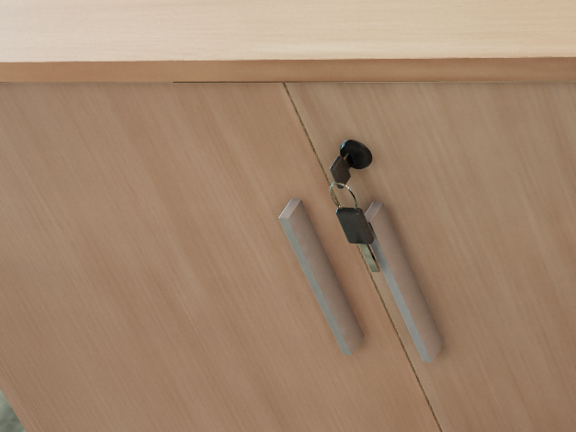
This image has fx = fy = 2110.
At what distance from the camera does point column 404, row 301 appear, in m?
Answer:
1.43
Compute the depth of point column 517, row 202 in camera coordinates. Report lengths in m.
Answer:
1.34
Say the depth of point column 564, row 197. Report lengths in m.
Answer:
1.32
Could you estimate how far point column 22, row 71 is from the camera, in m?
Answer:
1.49
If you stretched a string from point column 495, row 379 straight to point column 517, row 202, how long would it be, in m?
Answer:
0.18
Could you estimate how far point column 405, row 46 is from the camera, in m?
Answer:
1.31
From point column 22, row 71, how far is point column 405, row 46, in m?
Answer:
0.32
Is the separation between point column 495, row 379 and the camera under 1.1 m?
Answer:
no
